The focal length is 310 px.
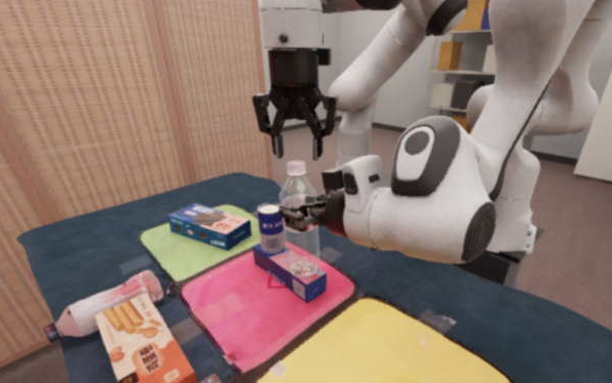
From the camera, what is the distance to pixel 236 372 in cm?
48.9

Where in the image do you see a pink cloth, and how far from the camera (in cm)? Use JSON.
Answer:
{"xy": [249, 313], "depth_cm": 60.3}

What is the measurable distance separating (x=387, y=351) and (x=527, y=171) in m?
0.503

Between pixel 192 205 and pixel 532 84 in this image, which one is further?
pixel 192 205

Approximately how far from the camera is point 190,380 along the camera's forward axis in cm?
43.8

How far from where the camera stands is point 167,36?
130.0cm

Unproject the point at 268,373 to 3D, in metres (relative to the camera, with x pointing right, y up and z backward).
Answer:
(-0.058, -0.289, -0.483)

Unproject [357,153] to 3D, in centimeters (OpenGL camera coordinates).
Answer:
(17.6, 12.2, -105.0)

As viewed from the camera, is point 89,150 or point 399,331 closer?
point 399,331

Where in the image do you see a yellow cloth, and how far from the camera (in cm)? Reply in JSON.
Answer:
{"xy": [432, 382], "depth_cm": 45.1}

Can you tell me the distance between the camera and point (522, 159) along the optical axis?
2.184ft

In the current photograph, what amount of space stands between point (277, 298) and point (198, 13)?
124.9cm

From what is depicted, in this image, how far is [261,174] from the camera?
182.7 cm

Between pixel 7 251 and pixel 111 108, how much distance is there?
646 mm

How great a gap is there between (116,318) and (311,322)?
13.09 inches

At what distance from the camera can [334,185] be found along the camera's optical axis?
1.415ft

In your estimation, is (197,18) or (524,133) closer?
(524,133)

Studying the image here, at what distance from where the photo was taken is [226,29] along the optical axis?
57.98 inches

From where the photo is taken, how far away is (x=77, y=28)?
1.148 meters
